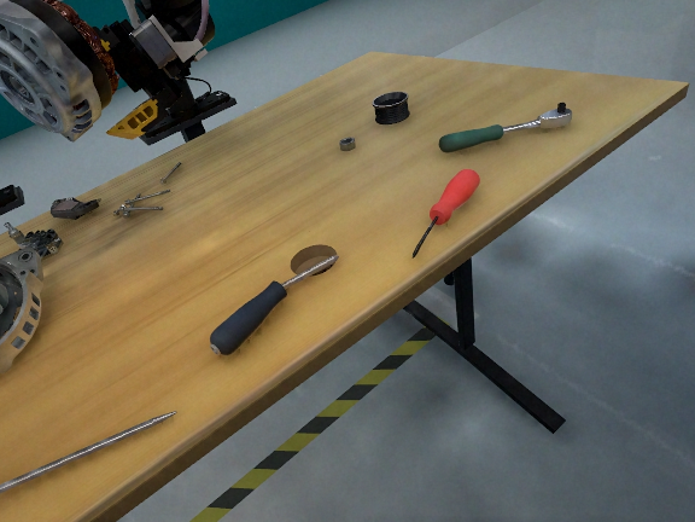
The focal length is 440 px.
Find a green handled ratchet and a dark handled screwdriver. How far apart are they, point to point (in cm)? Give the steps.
Green handled ratchet: at (468, 137), depth ≈ 54.3 cm
Dark handled screwdriver: at (243, 323), depth ≈ 38.7 cm
Gap across the image ≈ 33.2 cm
Depth gap = 54.3 - 38.7 = 15.6 cm
Total distance = √(gap across the image² + depth gap²) = √(33.2² + 15.6²) = 36.7 cm
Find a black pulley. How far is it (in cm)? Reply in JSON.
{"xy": [392, 106], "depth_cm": 65.4}
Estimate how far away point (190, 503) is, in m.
1.073
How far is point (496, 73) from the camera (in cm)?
72.1
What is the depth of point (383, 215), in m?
0.497
